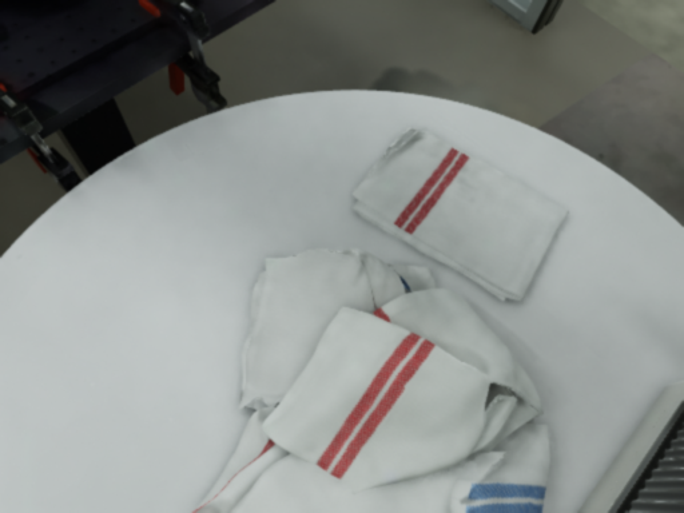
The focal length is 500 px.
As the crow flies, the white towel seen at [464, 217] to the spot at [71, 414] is 46.0cm.
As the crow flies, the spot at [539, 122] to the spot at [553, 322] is 128.2cm.
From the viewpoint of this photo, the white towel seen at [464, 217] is 59.1cm away.
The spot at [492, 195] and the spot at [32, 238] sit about 52.4cm from each other.
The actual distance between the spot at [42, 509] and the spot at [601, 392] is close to 54.4cm.
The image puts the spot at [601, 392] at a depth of 52.0cm.
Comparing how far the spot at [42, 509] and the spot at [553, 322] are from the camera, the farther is the spot at [553, 322].
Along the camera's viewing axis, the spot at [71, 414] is 46.9cm out.
